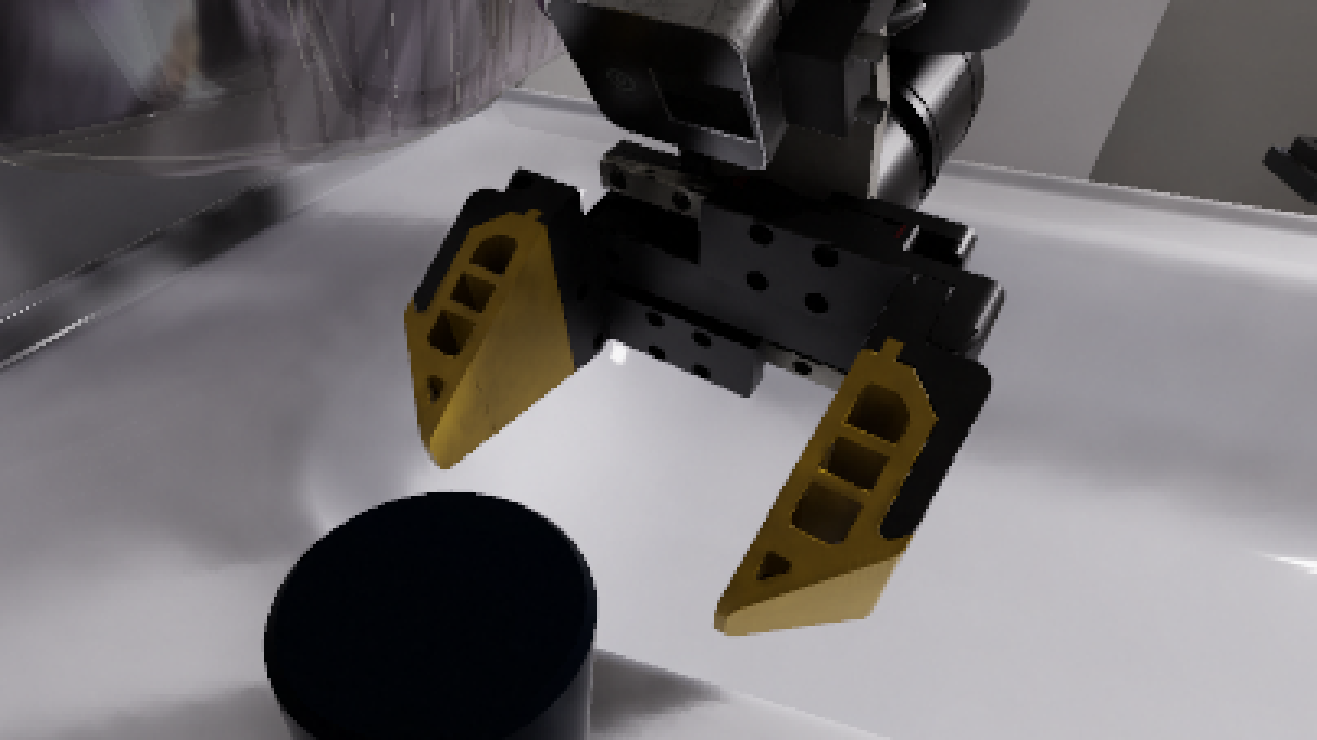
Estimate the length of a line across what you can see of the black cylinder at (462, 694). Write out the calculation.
Real size ≈ 4.6 cm
Edge pixels: (274, 694), (589, 694)
Size in pixels = 589 - 274 = 315 px
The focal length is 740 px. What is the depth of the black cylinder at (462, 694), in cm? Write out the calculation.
Distance = focal length · real size / size in pixels = 740 · 4.6 / 315 = 10.8 cm
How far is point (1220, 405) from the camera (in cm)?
39.4
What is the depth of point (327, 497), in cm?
22.9
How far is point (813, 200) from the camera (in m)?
0.17
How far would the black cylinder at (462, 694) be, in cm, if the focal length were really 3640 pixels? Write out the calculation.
Distance = focal length · real size / size in pixels = 3640 · 4.6 / 315 = 53.2 cm
